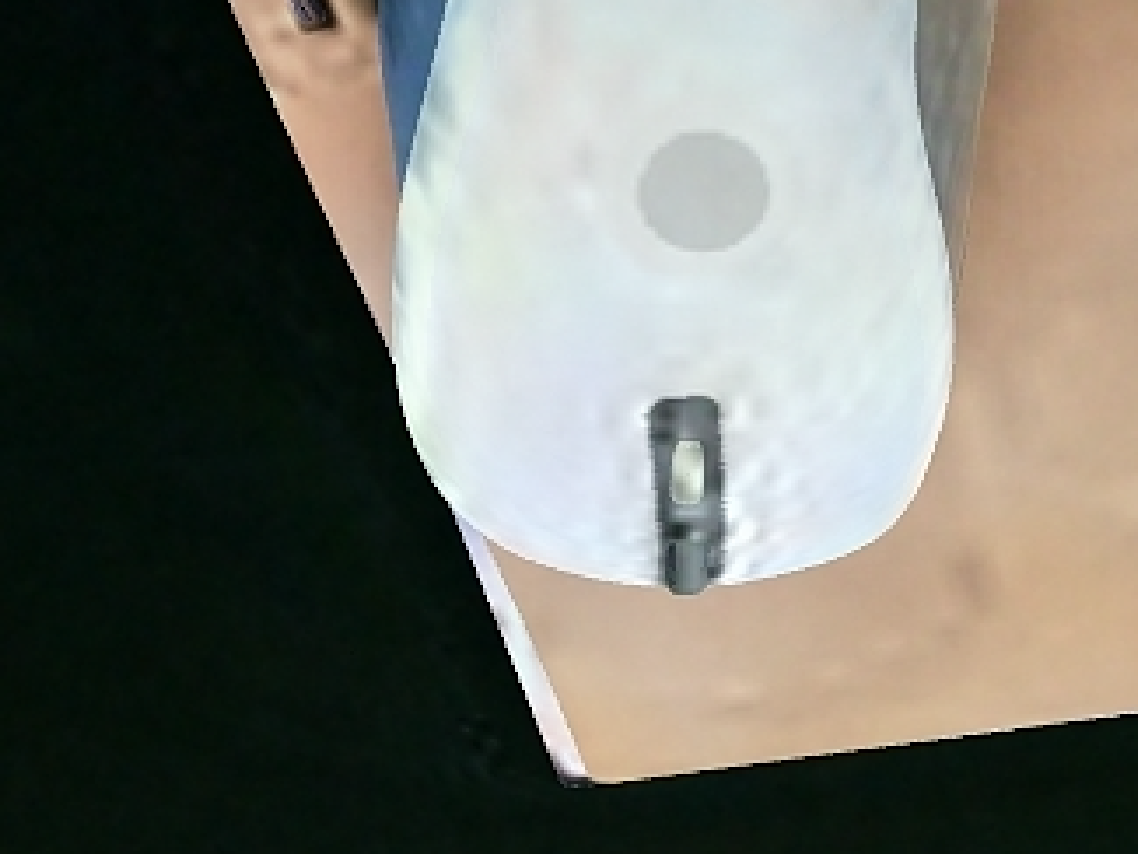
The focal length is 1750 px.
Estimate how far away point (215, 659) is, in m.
0.260
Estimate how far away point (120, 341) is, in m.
0.216
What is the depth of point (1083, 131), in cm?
18.5
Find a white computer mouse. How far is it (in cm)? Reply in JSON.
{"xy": [681, 89], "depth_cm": 14.3}
